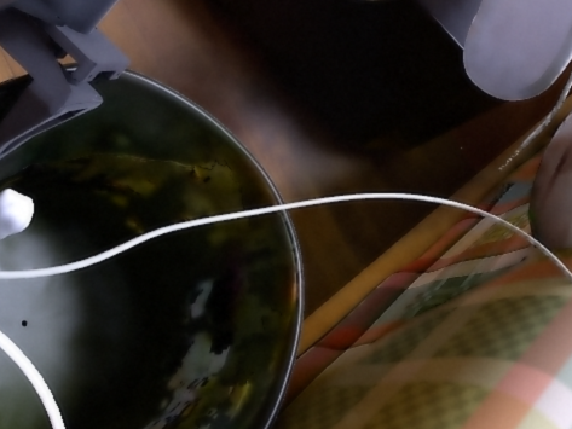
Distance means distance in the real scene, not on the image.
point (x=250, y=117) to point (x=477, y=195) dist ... 11.3 inches
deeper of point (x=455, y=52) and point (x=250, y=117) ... Point (x=250, y=117)
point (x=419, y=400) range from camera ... 15.4 inches
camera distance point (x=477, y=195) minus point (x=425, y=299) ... 10.6 inches
